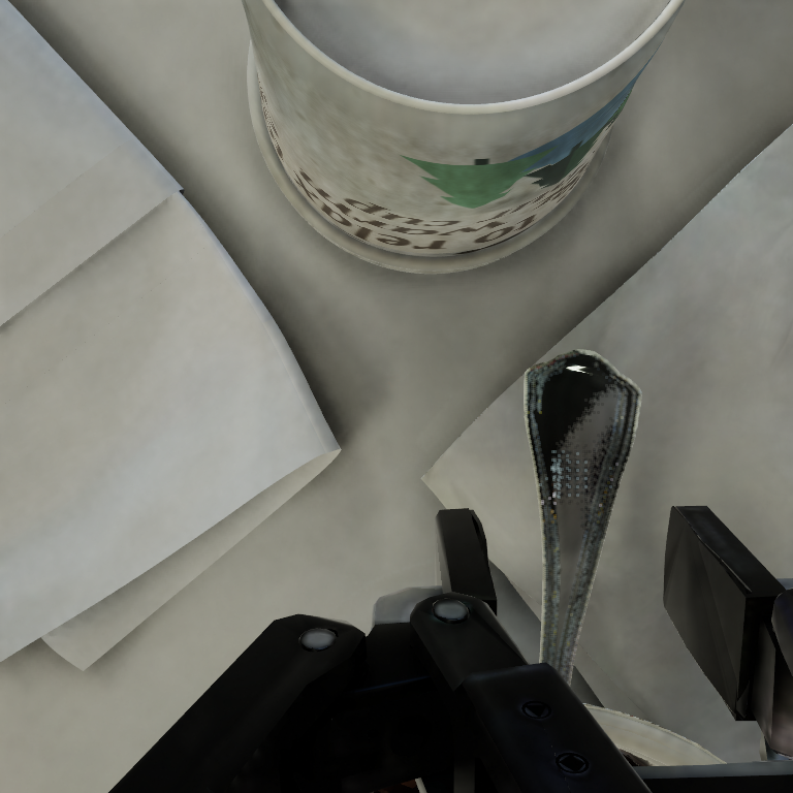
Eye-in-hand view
Question: sideways move needed to align with the spot at 488,399?
Answer: Around 6 mm left.

Question: Distance between end-effector fingertips and the spot at 291,487?
Answer: 99 mm in a straight line.

Question: You're trying to reach the spot at 332,179. Move left or right?
Answer: Left, no doubt.

Question: In the direction the gripper is pointing, how far off is the spot at 332,179?
Answer: About 13 mm along the axis.

Question: Forward distance along the gripper's pointing direction, fingertips to the spot at 488,399?
Answer: 81 mm more.

Question: How much up or down, in end-effector terms, separates the jaws' aim from the spot at 488,399?
Answer: 10 mm up in the tool frame.

